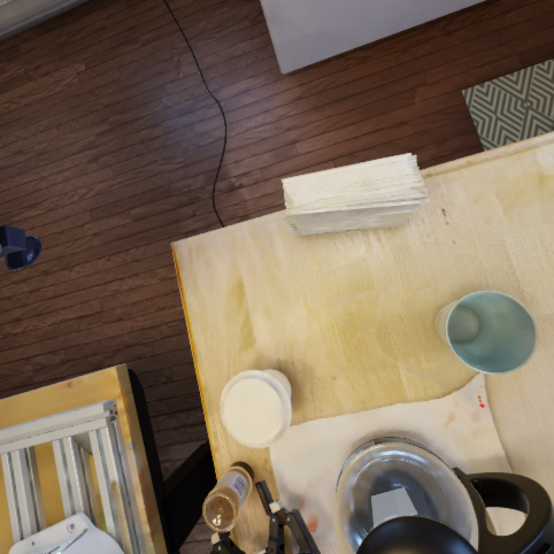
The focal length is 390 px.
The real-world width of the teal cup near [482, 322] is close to 86 millimeters.
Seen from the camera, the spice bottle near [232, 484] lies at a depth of 504 millimeters.
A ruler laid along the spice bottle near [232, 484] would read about 87 millimeters.
